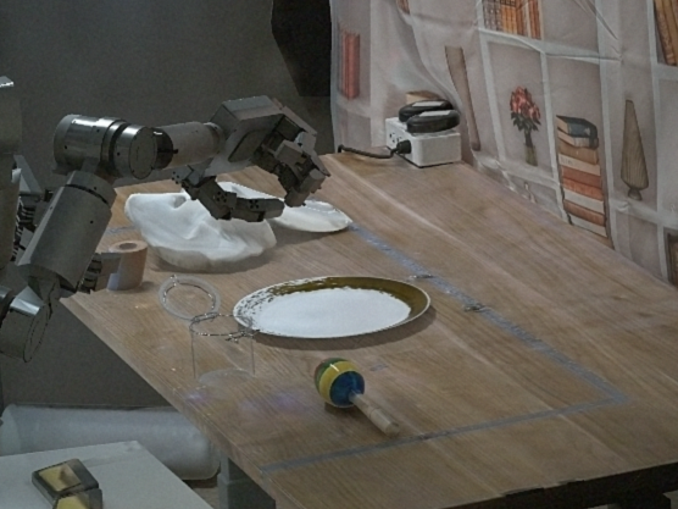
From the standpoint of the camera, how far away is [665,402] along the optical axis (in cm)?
448.7

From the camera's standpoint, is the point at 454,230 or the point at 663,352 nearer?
the point at 663,352

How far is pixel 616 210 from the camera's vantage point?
16.634ft

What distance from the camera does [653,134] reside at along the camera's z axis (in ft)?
16.196

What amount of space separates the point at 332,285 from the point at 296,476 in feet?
2.314

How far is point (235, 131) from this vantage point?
441.6 cm

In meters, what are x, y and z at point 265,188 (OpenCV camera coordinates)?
(-0.111, -0.099, 5.495)

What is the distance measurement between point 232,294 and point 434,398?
0.540m

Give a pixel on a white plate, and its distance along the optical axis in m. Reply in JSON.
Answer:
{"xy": [356, 304], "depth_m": 4.920}

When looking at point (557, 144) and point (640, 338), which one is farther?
point (557, 144)

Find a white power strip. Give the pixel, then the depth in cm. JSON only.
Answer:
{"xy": [403, 147], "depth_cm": 555.8}

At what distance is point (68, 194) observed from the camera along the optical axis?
4.241 metres

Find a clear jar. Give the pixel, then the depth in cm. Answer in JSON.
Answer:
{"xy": [212, 357], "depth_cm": 462.2}

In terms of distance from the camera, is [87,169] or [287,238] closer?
[87,169]

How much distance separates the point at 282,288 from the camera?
16.313 feet

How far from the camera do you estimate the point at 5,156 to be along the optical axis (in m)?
4.040

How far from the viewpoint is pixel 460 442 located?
4.394 meters

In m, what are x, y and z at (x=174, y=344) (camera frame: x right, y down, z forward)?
(-0.215, 0.119, 4.812)

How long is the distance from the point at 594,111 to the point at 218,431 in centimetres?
88.5

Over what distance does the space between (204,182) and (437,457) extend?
1.484 ft
